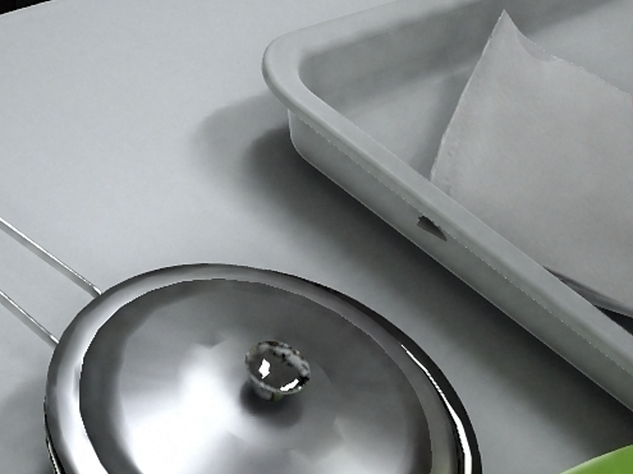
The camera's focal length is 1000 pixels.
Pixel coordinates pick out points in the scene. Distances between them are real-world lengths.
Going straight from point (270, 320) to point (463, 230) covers 0.08 metres.
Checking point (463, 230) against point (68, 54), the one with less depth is point (463, 230).
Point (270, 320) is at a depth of 0.24 metres.
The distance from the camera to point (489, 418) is 0.28 metres.
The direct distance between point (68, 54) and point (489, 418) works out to 0.20 metres.
